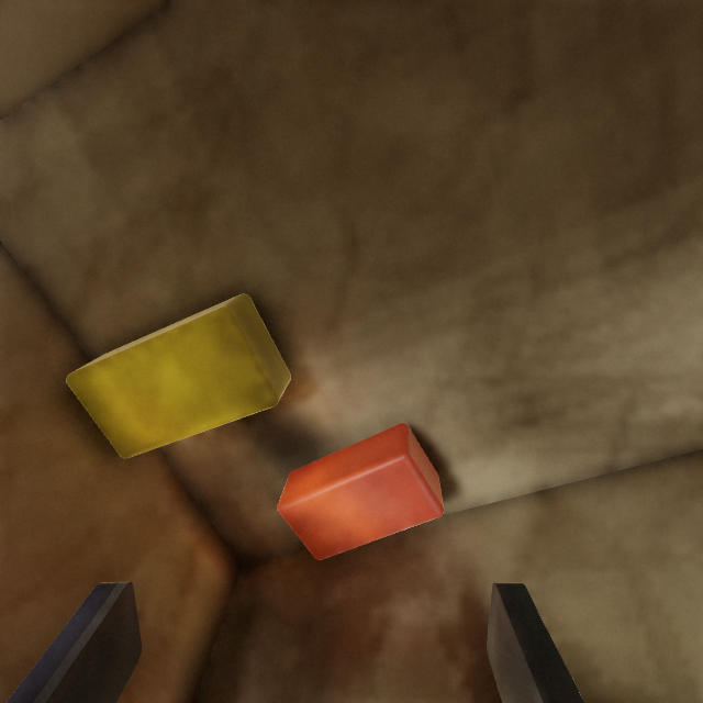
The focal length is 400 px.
Prompt: Quick check: how far is the yellow block at x=183, y=395 from the red block at x=387, y=489? Use a full sentence.
Response: The distance of the yellow block at x=183, y=395 from the red block at x=387, y=489 is about 7.4 cm.

Prompt: Depth reading at the yellow block at x=183, y=395? Use a full sentence.
Response: Judging by eye, the yellow block at x=183, y=395 is 13.1 cm from the camera.

Prompt: I'd like the distance from the camera to the red block at x=387, y=489. Use a full sentence.
Response: The distance from the camera to the red block at x=387, y=489 is 13.6 cm.

Prompt: what is distance of the point at x=98, y=12 to the camera
Use a full sentence.
Response: The point at x=98, y=12 is at a depth of 10.3 cm.

Prompt: Where along the depth axis is the point at x=615, y=422, counting from the camera? Use a full sentence.
Response: In camera coordinates, the point at x=615, y=422 has a depth of 14.3 cm.

